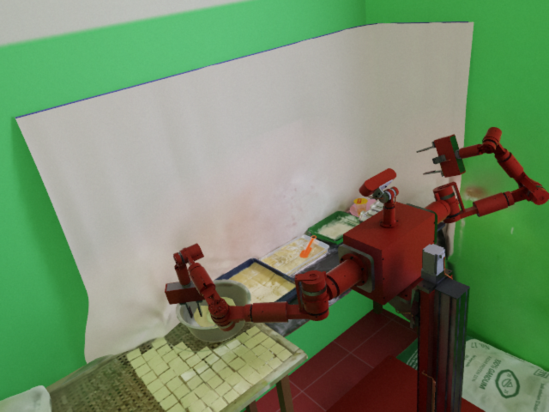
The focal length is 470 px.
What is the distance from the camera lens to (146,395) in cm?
159.4

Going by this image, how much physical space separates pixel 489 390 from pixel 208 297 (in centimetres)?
148.5

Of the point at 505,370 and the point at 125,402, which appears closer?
the point at 125,402

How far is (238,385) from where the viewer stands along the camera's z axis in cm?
157.5

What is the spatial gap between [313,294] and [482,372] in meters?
1.329

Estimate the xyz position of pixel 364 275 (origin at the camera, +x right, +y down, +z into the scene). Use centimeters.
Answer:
(29.8, 23.0, 153.3)

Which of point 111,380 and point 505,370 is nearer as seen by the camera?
point 111,380

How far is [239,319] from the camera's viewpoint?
1.529m

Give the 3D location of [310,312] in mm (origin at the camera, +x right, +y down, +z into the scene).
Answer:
(112, 335, 1461)

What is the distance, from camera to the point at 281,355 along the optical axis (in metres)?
1.671

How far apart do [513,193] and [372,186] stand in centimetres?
67.4

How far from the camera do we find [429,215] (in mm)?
1650

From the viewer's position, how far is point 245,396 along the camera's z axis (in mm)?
1520

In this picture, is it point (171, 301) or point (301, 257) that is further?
point (301, 257)

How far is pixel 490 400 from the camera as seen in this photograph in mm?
2145

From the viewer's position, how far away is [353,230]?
5.344ft

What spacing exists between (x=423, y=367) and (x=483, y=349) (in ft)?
2.964
